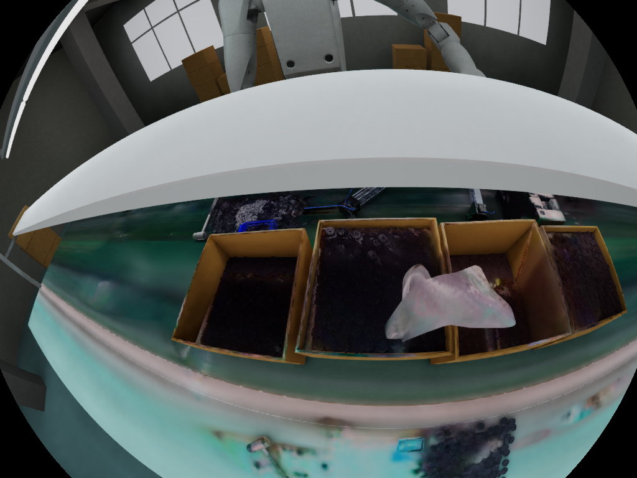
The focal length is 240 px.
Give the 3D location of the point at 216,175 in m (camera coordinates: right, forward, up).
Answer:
(-0.089, 0.190, 0.055)

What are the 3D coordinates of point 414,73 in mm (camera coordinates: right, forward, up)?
(138, 262, 237)

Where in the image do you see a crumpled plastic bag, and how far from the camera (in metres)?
(454, 294), 0.339 metres

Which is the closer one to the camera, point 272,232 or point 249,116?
point 249,116

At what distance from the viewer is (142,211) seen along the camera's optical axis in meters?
1.10

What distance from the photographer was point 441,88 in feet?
0.73

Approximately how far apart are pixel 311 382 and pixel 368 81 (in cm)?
62.9

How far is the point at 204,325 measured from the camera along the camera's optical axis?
1.882 feet

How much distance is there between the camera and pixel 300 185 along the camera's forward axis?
191mm

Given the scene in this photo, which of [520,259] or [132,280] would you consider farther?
[132,280]

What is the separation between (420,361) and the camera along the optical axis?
0.50m

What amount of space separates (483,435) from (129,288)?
53.14 inches

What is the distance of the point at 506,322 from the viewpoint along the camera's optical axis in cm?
30.4

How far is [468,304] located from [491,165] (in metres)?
0.27

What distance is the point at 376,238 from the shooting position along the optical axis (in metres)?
0.55

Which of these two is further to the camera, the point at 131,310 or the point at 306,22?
the point at 131,310

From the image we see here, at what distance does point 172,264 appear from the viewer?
82.8 centimetres

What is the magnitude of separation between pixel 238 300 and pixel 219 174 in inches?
19.63
